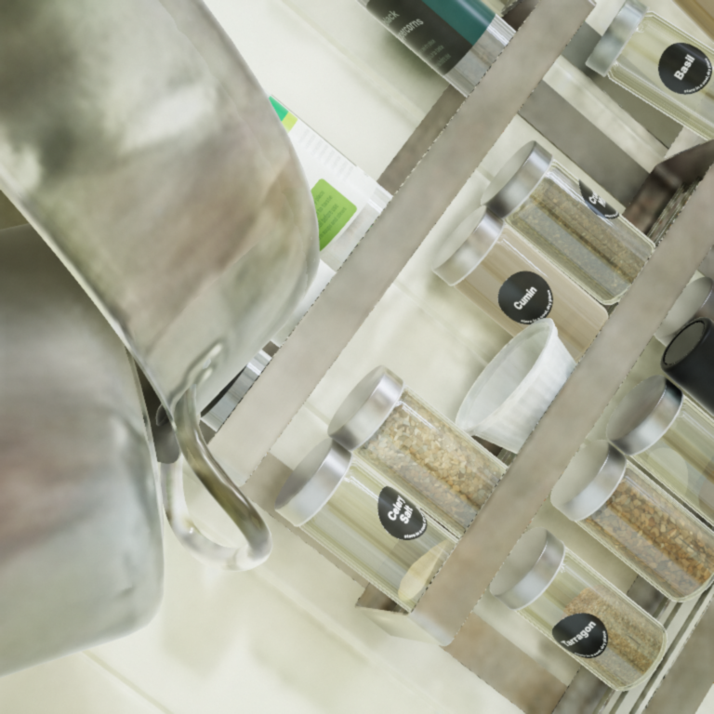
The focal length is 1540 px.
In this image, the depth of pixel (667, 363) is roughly 0.815 m.
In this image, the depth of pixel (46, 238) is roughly 0.411 m.
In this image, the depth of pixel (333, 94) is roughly 0.831 m.
